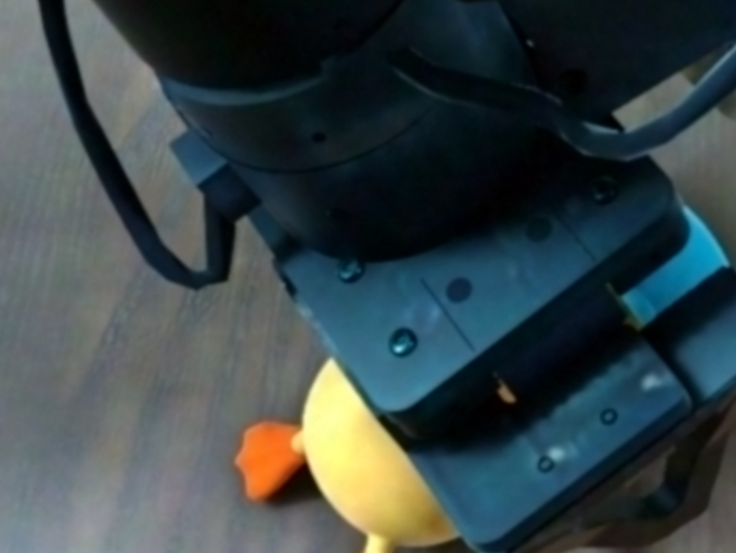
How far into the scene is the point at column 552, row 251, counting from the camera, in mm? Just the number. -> 342
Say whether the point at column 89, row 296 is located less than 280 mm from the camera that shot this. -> No.
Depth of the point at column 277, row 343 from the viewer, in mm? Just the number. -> 488
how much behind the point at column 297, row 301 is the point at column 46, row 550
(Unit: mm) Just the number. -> 102
